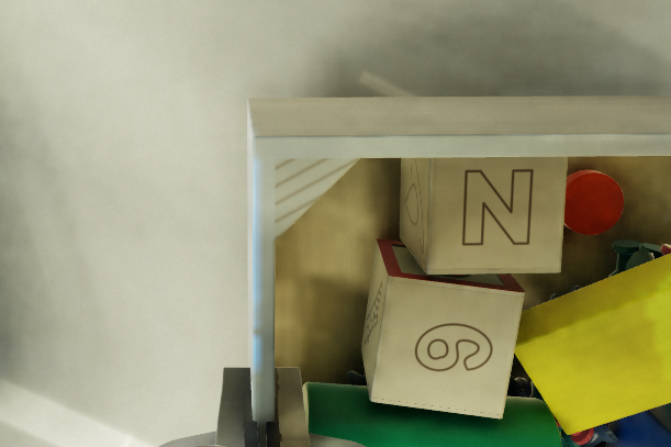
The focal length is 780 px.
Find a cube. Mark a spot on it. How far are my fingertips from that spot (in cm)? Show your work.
Where the fingertips would meet: at (261, 409), depth ≈ 16.8 cm
Cube: at (406, 348), depth ≈ 17.1 cm
Ahead = object depth − fingertip depth = 17.1 − 16.8 = 0.3 cm
Right of the fingertips ≈ 3.2 cm
Down from the fingertips ≈ -1.2 cm
Total distance = √(ahead² + right² + down²) = √(0.3² + 3.2² + (-1.2)²) = 3.4 cm
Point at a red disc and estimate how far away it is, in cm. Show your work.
Location: (600, 213)
Opposite edges: (592, 234), (596, 171)
Apparent size = √((596 − 592)² + (234 − 171)²) = 63 px
Actual size ≈ 1.6 cm
Distance = focal length × actual size ÷ apparent size = 780 × 1.6 ÷ 63 = 19.8 cm
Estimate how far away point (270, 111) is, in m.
0.166
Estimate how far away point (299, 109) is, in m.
0.169
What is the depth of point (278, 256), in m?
0.198
